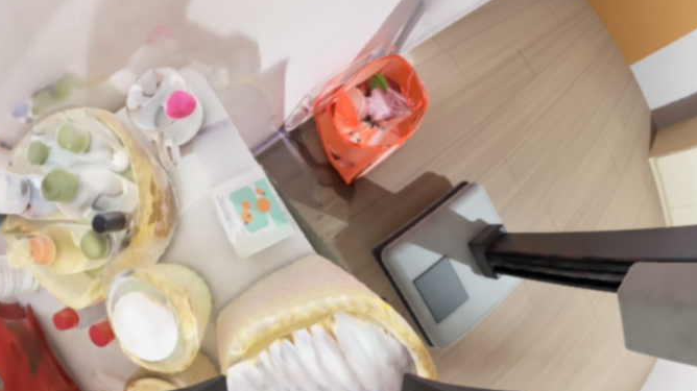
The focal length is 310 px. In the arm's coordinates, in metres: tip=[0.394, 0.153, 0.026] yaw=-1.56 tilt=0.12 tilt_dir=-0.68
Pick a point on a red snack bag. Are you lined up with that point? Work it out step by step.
Red snack bag: at (7, 345)
Going straight down, the gripper lands at: (304, 336)
Error right in the picture ≈ -0.360 m
Error up in the picture ≈ -0.090 m
Picture right, in the arm's axes = (cos(yaw), sin(yaw)) = (cos(-1.56), sin(-1.56)) = (0.011, -1.000)
Picture up, in the arm's axes = (-sin(yaw), cos(yaw)) = (1.000, 0.011)
Move = error right * picture right + error up * picture up = -0.360 * (0.011, -1.000) + (-0.090) * (1.000, 0.011) = (-0.094, 0.359) m
Target = tip + move = (0.394, 0.153) + (-0.094, 0.359) = (0.300, 0.512) m
Distance to move = sqrt((-0.094)^2 + 0.359^2) = 0.371 m
Lined up (within 0.02 m)? 0.371 >= 0.02, so no
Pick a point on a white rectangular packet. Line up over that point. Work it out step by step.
White rectangular packet: at (250, 234)
Going straight down, the gripper lands at: (304, 336)
Error right in the picture ≈ -0.044 m
Error up in the picture ≈ 0.074 m
Picture right, in the arm's axes = (cos(yaw), sin(yaw)) = (cos(-1.56), sin(-1.56)) = (0.011, -1.000)
Picture up, in the arm's axes = (-sin(yaw), cos(yaw)) = (1.000, 0.011)
Move = error right * picture right + error up * picture up = -0.044 * (0.011, -1.000) + 0.074 * (1.000, 0.011) = (0.074, 0.045) m
Target = tip + move = (0.394, 0.153) + (0.074, 0.045) = (0.468, 0.198) m
Distance to move = sqrt(0.074^2 + 0.045^2) = 0.087 m
Lined up to begin with (within 0.02 m)? 0.087 >= 0.02, so no
